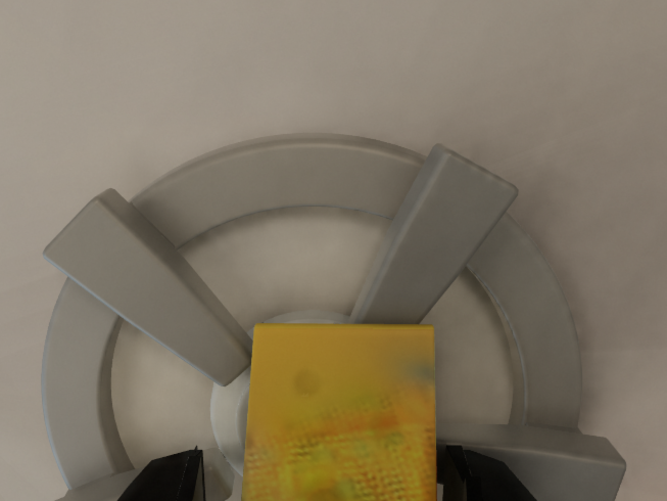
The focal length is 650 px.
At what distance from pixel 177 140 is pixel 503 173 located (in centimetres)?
7.4

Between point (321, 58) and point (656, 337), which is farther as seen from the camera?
point (656, 337)

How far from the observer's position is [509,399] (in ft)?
0.55

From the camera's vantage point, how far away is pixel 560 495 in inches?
5.85

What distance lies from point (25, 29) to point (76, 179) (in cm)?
3.3

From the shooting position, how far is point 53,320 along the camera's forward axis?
14.9 centimetres

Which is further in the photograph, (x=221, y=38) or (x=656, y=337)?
(x=656, y=337)

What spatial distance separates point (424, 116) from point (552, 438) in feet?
0.26

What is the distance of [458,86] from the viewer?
0.15 metres

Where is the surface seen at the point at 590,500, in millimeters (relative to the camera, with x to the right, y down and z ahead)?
(58, 57, 149)

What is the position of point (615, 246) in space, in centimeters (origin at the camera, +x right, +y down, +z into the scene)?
(6.7, -0.1, 15.7)

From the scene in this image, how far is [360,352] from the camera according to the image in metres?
0.13

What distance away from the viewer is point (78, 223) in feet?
0.42

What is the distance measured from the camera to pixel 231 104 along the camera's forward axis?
14.5 centimetres

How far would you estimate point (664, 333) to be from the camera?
0.16 m

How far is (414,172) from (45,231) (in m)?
0.09

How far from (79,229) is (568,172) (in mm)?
107

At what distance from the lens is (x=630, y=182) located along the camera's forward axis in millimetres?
153

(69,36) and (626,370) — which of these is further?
(626,370)

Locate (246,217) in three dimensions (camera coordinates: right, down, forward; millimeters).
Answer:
(-20, -8, 151)

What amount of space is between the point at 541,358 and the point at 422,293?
0.131ft
